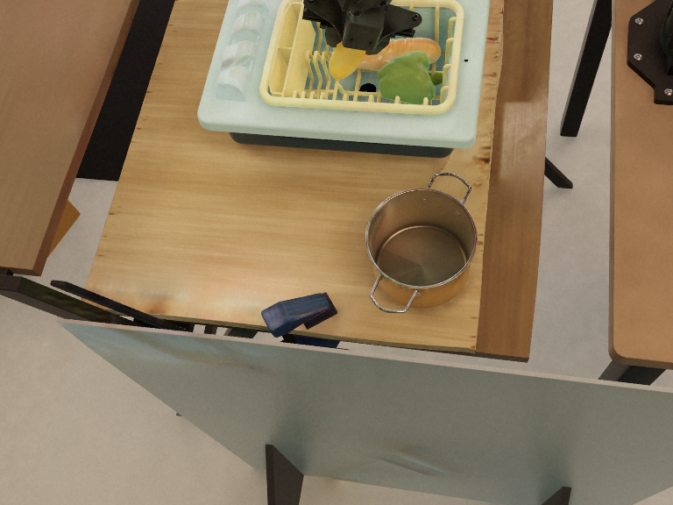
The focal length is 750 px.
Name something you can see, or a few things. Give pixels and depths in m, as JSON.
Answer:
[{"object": "yellow dish rack", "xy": [293, 61], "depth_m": 0.726}, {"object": "metal pot", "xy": [437, 235], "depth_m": 0.721}, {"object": "green pepper", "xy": [402, 71], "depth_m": 0.709}]

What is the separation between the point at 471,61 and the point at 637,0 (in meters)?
0.280

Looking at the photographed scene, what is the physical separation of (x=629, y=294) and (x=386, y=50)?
33.4 centimetres

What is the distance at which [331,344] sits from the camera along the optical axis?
76.4cm

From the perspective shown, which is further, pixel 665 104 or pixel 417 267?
pixel 665 104

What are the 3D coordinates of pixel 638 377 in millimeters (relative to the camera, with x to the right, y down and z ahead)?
(323, 134, 798)

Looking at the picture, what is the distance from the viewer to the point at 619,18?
0.840 m

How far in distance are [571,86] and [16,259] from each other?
3.824 feet

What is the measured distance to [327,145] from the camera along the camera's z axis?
0.760 metres

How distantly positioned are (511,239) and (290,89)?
0.847 ft

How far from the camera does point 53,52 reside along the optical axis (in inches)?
30.41

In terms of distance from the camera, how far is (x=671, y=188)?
74.6 centimetres

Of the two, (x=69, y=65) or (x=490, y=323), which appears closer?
(x=490, y=323)

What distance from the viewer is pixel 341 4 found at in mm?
584

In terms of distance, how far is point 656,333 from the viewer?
686mm

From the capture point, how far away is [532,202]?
739 millimetres

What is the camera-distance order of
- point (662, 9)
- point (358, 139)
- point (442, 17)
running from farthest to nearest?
point (662, 9), point (442, 17), point (358, 139)

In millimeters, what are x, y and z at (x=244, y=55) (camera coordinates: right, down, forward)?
(-88, -189, 717)
